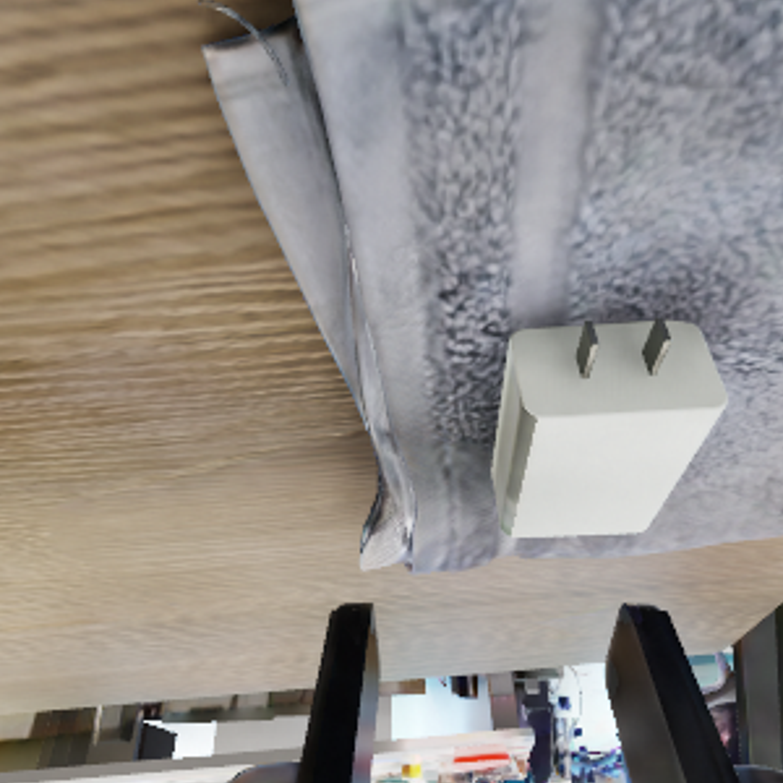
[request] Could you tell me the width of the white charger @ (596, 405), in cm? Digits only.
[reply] 4.4
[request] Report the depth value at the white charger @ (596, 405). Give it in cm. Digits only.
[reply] 10.4
